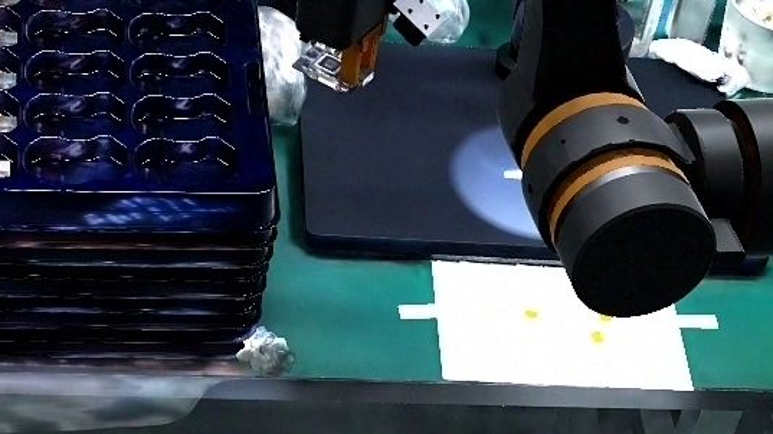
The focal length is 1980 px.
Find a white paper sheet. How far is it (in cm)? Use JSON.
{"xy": [556, 345], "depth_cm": 161.1}
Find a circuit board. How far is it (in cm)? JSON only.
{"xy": [327, 68], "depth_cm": 148.3}
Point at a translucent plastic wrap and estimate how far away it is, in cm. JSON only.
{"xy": [163, 398], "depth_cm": 153.2}
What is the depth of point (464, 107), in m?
1.785
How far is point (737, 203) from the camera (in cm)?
113.4
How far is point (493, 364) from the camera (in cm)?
158.9
